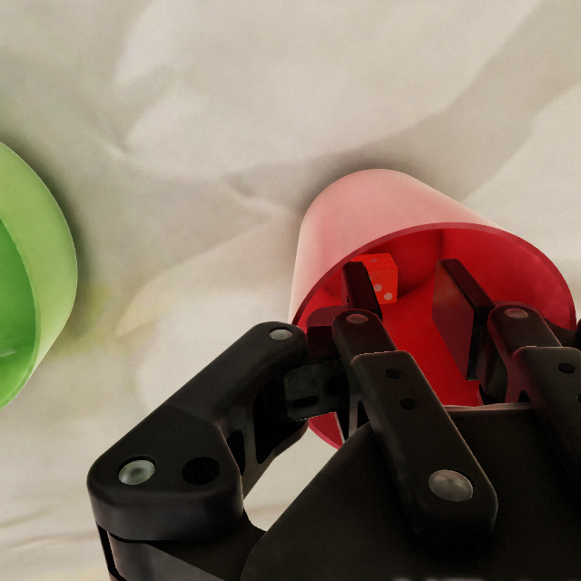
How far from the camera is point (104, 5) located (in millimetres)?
174

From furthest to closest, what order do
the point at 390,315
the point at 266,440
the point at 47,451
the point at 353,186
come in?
the point at 47,451 → the point at 390,315 → the point at 353,186 → the point at 266,440

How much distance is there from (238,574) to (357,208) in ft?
0.333

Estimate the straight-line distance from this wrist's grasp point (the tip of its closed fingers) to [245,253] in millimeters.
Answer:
67

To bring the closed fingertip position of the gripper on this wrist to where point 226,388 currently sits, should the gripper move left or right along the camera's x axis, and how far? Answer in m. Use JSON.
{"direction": "left", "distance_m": 0.047}

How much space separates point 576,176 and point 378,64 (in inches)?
3.48

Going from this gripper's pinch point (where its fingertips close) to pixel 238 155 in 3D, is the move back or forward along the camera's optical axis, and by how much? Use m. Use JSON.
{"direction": "forward", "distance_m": 0.030}

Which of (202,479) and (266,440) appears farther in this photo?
(266,440)

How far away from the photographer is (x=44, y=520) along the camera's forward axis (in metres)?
0.279

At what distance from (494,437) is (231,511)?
4.6 cm

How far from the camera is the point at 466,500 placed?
0.069 m

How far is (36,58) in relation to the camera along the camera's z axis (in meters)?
0.182

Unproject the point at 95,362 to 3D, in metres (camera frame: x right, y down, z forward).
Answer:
(-0.084, 0.031, 0.227)

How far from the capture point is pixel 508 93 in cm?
19.4

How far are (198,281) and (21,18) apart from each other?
109mm

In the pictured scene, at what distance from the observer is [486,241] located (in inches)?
6.55

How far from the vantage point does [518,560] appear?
0.068m

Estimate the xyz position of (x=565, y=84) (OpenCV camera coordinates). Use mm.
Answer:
(101, -75, 193)

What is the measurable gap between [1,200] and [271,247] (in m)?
0.095

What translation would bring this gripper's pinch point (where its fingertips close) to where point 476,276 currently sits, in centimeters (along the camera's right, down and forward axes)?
(3.0, -0.4, 1.2)

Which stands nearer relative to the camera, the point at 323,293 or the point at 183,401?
the point at 183,401

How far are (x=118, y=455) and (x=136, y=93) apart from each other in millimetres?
145

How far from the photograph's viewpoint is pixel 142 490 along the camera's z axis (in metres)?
0.078

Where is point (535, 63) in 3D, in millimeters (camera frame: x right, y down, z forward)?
(89, -83, 191)

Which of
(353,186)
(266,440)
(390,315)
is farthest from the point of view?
(390,315)

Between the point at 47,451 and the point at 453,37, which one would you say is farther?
the point at 47,451

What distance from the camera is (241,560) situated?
7.6 cm
